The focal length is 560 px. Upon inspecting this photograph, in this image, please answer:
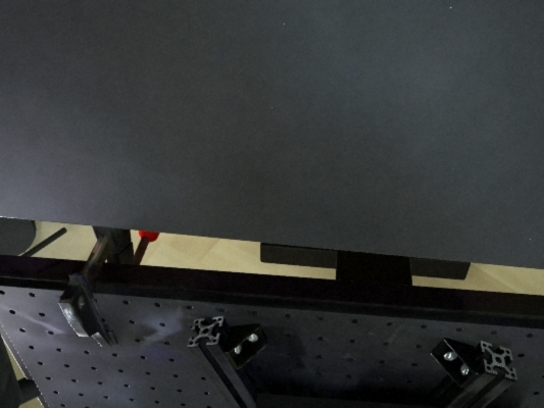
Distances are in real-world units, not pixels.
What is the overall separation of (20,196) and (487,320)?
1.310 ft

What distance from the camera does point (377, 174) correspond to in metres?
0.39

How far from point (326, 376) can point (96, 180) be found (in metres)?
0.30

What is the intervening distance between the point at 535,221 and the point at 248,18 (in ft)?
0.82

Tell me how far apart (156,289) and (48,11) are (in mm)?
263

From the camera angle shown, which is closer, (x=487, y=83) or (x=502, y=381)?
(x=487, y=83)

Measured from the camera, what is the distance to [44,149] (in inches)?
16.06

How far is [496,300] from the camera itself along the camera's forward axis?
48.8 centimetres

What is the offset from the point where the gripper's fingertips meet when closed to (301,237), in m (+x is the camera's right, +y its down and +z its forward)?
(0.017, 0.012, 0.348)

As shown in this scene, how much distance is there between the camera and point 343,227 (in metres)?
0.43

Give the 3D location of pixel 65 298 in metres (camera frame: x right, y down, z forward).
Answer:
(-0.175, 0.080, 0.475)

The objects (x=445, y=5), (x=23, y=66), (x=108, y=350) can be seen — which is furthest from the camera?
(x=108, y=350)

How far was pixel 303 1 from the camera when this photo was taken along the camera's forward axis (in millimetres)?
313

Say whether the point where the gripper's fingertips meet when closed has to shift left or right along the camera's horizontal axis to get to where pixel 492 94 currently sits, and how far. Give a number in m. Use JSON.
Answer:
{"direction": "right", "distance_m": 0.128}

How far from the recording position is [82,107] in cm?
37.9

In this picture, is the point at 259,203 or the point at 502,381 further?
the point at 502,381

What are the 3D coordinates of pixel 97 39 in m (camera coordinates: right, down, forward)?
(-0.107, -0.101, 0.344)

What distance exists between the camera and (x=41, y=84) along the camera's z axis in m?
0.37

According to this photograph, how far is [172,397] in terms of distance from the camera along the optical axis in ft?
2.04

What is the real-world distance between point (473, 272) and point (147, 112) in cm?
130.4

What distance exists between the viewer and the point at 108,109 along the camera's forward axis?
14.88 inches

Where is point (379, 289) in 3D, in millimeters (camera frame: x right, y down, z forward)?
(97, 77, 501)

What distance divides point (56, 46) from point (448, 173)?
0.27m

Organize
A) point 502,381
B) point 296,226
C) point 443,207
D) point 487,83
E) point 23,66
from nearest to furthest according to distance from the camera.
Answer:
1. point 487,83
2. point 23,66
3. point 443,207
4. point 296,226
5. point 502,381

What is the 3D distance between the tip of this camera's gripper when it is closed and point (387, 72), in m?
0.27

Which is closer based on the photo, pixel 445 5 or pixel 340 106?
pixel 445 5

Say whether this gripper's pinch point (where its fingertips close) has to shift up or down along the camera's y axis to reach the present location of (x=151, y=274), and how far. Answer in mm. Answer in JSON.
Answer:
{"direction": "down", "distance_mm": 52}
